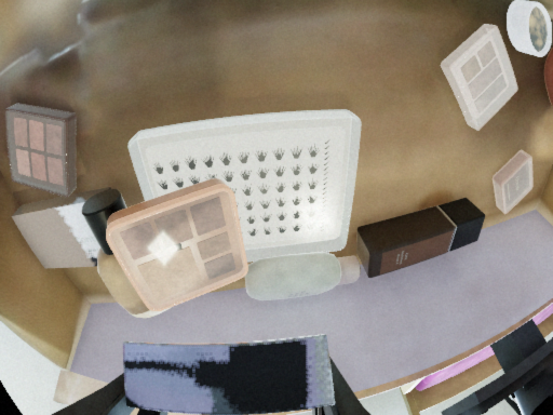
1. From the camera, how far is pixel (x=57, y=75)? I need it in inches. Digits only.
4.4
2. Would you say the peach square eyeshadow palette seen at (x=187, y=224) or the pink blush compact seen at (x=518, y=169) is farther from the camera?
pink blush compact
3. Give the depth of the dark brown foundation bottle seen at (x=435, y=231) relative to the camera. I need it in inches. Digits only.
7.1
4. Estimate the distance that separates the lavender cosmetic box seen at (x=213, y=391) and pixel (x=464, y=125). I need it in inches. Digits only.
8.8
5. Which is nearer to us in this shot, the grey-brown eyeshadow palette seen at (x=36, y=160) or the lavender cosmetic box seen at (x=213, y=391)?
lavender cosmetic box
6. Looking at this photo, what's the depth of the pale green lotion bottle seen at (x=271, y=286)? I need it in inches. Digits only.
6.8
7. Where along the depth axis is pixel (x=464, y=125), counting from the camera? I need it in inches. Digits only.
6.5
